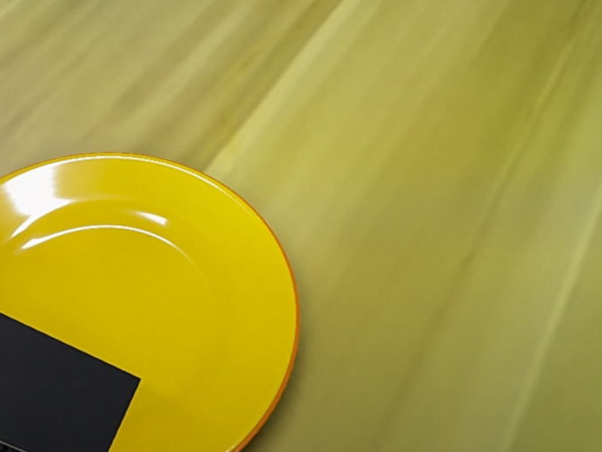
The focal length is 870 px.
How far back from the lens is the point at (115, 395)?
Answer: 0.237 m
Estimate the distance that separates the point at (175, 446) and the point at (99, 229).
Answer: 0.097 m
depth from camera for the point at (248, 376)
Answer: 0.317 m
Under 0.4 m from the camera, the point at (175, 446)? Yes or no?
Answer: Yes
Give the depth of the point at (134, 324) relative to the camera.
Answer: 0.331 m
